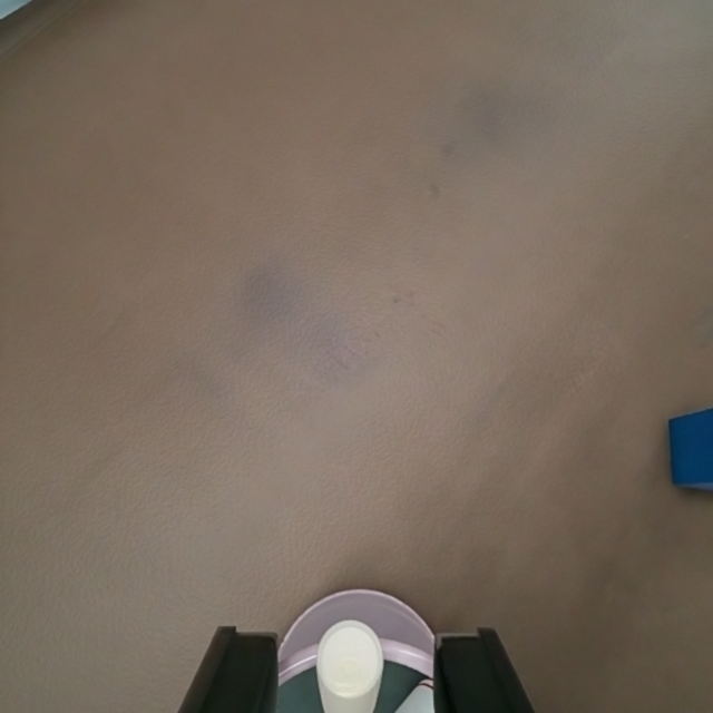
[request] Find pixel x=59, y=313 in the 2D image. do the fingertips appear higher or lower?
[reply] Lower.
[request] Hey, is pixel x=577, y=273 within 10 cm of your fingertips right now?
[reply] No.
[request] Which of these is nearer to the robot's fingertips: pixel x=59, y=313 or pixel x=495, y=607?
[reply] Pixel x=495, y=607.
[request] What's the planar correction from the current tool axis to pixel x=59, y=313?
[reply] Left: 17.1 cm, then up: 9.8 cm.
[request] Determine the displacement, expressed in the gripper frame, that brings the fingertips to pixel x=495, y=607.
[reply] Right: 6.6 cm, then down: 4.5 cm, then forward: 9.6 cm.
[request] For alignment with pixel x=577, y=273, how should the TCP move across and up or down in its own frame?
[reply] Right: 13.4 cm, then up: 12.3 cm.
